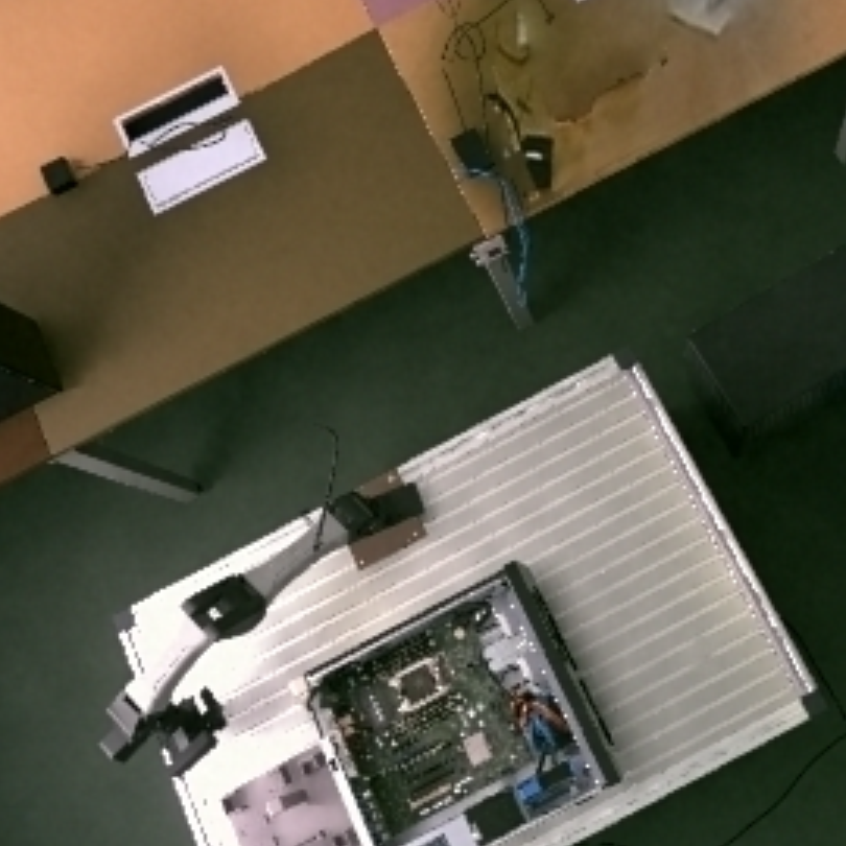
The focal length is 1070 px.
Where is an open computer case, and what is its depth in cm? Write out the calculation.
Position in the image: (374, 706)
Edge pixels: (339, 792), (576, 667)
Apparent size = sqrt((576 - 339)**2 + (792 - 667)**2) = 268 px
True size ~ 47.1 cm
Depth = focal length * true size / apparent size = 1070 * 47.1 / 268 = 188.0 cm
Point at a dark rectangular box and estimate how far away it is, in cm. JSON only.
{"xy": [800, 349], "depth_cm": 256.7}
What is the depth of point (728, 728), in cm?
200.2
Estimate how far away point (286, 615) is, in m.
2.14
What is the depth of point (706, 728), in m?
2.01
